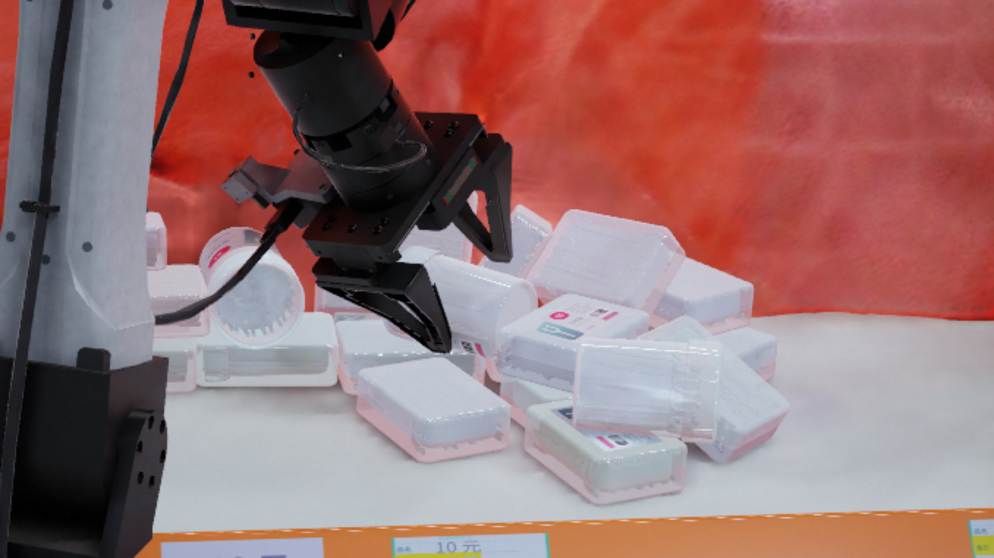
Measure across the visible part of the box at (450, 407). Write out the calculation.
Physical size ≈ 7.8 cm
Edges: (366, 420), (502, 399)
Size in pixels = √((502 - 366)² + (420 - 399)²) = 138 px
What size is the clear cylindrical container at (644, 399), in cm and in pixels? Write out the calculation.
Physical size ≈ 5.7 cm
Edges: (574, 382), (684, 390)
Size in pixels = √((684 - 574)² + (390 - 382)²) = 110 px
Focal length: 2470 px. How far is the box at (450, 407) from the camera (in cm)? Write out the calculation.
Depth = focal length · physical size / size in pixels = 2470 · 7.8 / 138 = 139.6 cm
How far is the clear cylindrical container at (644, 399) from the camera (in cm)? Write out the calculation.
Depth = focal length · physical size / size in pixels = 2470 · 5.7 / 110 = 128.0 cm
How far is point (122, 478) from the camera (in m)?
1.003
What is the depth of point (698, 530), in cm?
123.3
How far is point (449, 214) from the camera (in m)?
1.329
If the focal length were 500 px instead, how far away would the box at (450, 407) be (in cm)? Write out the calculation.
Depth = focal length · physical size / size in pixels = 500 · 7.8 / 138 = 28.3 cm
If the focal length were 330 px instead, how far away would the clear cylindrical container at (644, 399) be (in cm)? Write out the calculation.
Depth = focal length · physical size / size in pixels = 330 · 5.7 / 110 = 17.1 cm
